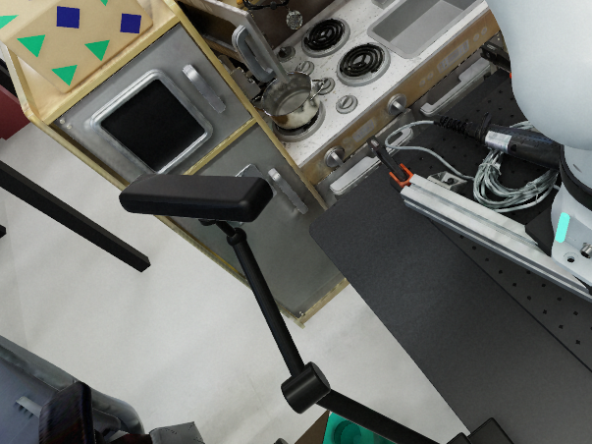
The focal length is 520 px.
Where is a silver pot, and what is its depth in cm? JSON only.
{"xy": [289, 101], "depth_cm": 124.1}
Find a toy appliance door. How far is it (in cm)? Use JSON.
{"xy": [147, 111], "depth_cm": 87.4}
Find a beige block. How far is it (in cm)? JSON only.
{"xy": [50, 27], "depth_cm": 73.1}
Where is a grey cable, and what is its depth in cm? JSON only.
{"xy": [511, 195], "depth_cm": 73.7}
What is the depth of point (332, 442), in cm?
115.6
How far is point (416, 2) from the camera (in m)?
1.332
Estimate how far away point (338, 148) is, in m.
1.179
